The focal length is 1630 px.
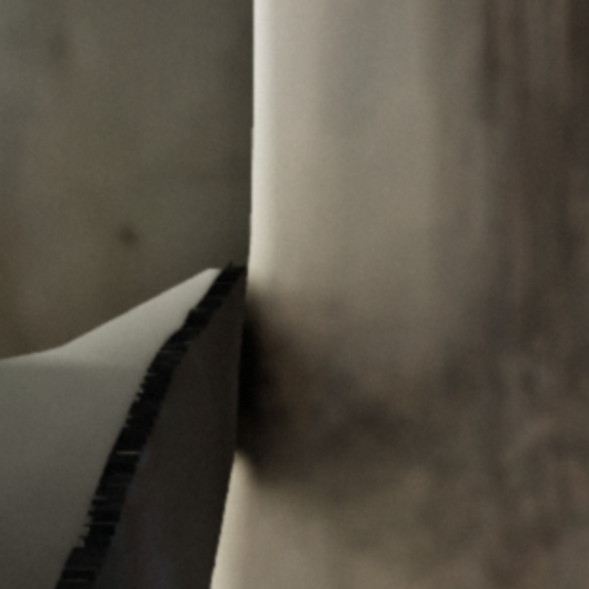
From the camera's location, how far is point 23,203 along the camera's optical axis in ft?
0.525

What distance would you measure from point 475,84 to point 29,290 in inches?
3.63

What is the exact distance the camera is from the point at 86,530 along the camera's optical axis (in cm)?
8.1

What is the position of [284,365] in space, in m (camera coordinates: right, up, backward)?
(-0.001, -0.005, -0.108)

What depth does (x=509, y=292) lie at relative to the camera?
0.076 metres

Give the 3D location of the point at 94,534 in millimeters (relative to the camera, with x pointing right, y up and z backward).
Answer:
(-10, -12, -81)

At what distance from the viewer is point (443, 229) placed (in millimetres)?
81

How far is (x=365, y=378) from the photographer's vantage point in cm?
9.4

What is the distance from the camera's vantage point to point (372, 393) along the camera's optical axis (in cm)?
9.3

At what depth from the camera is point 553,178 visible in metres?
0.074

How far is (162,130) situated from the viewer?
15.7 centimetres

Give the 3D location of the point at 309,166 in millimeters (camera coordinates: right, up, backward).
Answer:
(1, 8, -102)

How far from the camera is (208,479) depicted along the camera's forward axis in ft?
0.360
